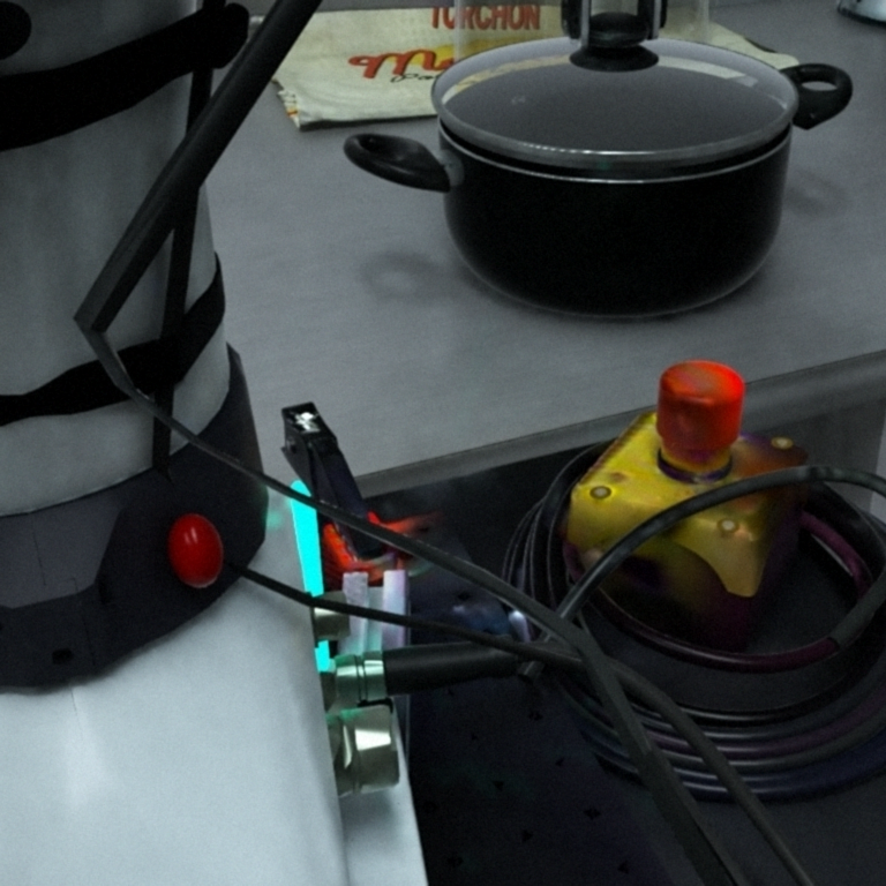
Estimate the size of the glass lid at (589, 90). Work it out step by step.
Actual size ≈ 24.5 cm
Endpoints: (430, 90), (797, 90)
Apparent size = 797 - 430 = 367 px
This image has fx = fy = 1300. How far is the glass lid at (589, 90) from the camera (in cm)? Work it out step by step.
Distance from the camera = focal length * actual size / apparent size = 1300 * 24.5 / 367 = 86.8 cm
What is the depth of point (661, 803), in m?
0.33
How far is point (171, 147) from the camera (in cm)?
28.1
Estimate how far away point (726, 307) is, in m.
0.89
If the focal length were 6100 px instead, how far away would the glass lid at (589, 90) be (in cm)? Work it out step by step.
Distance from the camera = focal length * actual size / apparent size = 6100 * 24.5 / 367 = 407.2 cm
